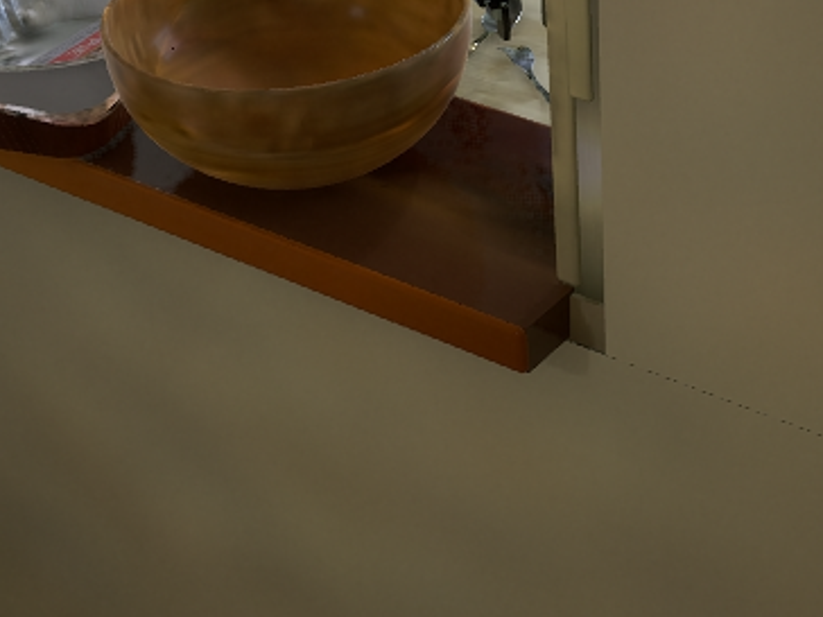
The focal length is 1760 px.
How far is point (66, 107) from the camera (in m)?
1.447
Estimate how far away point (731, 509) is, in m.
1.245
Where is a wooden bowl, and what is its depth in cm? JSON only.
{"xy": [313, 105], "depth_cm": 123.0}
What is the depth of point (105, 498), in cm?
176.3
